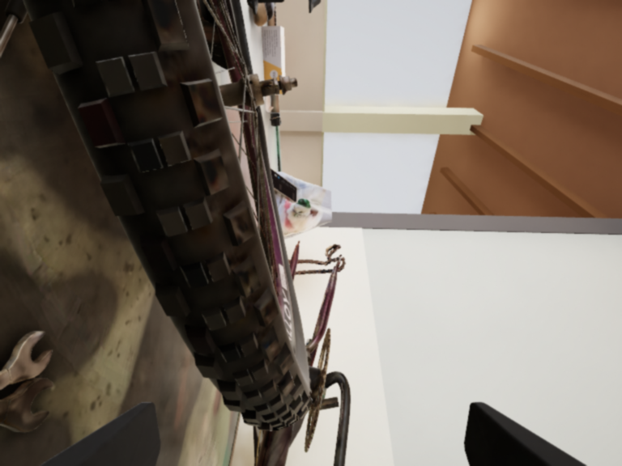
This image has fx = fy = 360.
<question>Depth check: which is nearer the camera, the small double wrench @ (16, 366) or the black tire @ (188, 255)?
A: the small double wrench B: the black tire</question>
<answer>B</answer>
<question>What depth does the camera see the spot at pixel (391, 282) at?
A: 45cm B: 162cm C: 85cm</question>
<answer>B</answer>
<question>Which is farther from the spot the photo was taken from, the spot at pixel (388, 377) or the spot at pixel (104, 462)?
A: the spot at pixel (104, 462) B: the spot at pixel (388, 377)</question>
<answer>B</answer>
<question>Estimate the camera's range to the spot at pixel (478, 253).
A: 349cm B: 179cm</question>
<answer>B</answer>
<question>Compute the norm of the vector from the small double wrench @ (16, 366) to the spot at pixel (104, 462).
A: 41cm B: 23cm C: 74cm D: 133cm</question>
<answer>B</answer>
